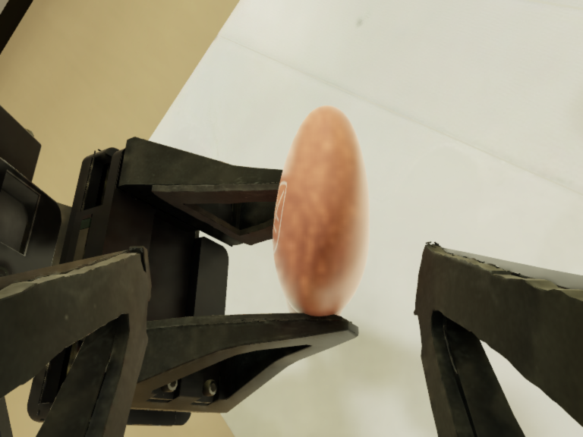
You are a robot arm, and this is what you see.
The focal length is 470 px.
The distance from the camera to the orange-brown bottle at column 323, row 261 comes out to 101 mm.
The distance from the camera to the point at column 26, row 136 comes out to 142 mm.
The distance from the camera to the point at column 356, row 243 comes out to 104 mm.
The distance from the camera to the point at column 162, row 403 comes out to 158 mm.
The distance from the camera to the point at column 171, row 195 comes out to 167 mm.
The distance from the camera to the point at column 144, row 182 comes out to 167 mm.
